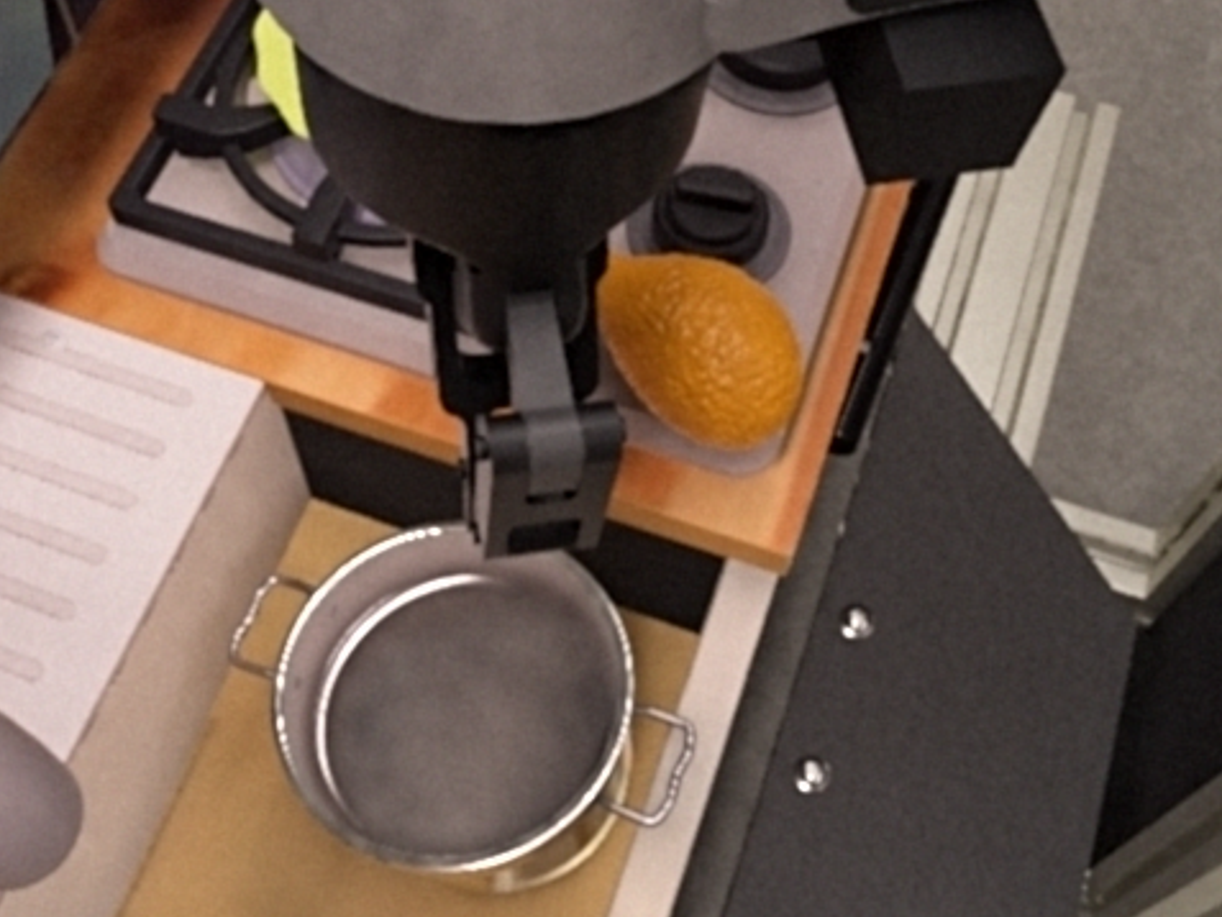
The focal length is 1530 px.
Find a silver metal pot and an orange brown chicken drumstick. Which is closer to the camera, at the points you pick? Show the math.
Silver metal pot: pixel (439, 703), depth ≈ 48.1 cm
Orange brown chicken drumstick: pixel (751, 380), depth ≈ 42.2 cm
Compare the depths: 42.2 < 48.1
Closer to the camera: orange brown chicken drumstick
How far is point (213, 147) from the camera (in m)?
0.506
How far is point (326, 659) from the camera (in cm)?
49.3
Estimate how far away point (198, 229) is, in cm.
49.3
